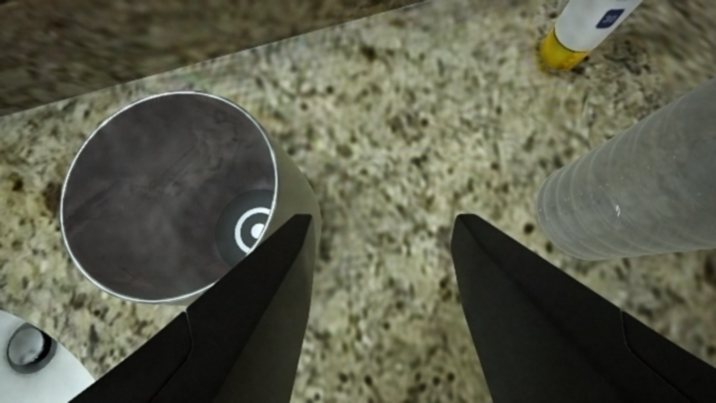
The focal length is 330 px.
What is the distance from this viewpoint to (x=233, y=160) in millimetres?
196

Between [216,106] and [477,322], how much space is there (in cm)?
12.3

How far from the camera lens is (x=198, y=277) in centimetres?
18.7

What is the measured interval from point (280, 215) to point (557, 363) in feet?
0.31

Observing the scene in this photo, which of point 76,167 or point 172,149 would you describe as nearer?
point 76,167

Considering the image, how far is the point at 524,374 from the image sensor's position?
0.162 ft

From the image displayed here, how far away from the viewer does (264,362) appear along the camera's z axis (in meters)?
0.05

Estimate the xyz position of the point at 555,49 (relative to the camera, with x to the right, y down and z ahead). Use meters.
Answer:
(0.140, -0.107, 0.233)

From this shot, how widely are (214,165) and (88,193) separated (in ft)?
0.23

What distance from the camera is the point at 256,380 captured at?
43 millimetres

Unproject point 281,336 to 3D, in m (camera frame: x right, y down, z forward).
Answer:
(-0.012, 0.021, 0.052)

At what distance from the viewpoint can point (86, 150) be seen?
123 millimetres

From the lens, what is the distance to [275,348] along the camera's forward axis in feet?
0.16

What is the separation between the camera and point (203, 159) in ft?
0.60

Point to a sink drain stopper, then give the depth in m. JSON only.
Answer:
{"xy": [26, 350], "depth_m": 0.349}

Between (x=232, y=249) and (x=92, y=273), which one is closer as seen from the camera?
(x=92, y=273)

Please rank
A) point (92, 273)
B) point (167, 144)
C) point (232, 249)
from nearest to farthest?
point (92, 273) → point (167, 144) → point (232, 249)

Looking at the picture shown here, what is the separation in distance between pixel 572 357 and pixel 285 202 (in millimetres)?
100
